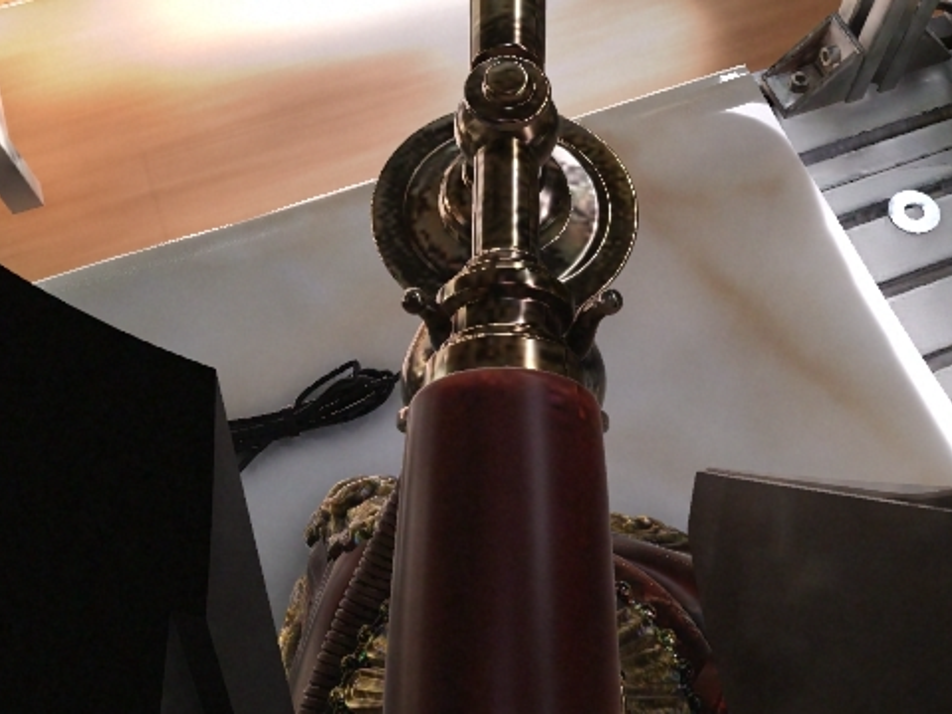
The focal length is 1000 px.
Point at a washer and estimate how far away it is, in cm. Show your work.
Pixel: (933, 215)
Edge pixels: (890, 201), (935, 223)
Size in the image = sqrt((935 - 890)**2 + (223 - 201)**2) = 50 px
Physical size ~ 2.3 cm
Distance = focal length * physical size / size in the image = 1000 * 2.3 / 50 = 46.0 cm
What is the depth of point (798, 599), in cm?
8.7
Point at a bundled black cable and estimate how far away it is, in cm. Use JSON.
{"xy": [248, 431], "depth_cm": 41.0}
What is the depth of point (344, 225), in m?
0.47
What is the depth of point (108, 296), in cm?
45.2
